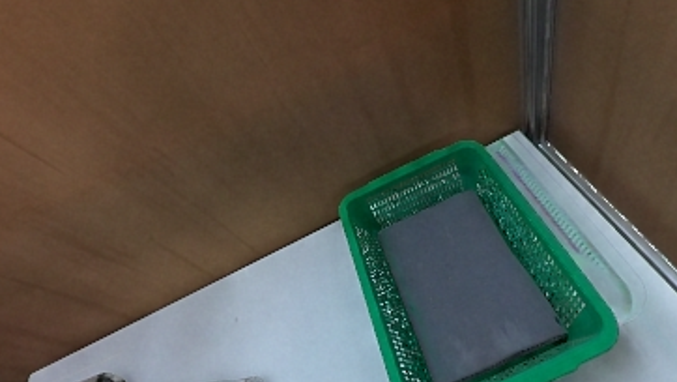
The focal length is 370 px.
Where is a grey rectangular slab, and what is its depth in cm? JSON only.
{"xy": [477, 324], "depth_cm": 50.5}
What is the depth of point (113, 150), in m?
0.485
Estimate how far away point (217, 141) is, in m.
0.529
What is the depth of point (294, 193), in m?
0.654
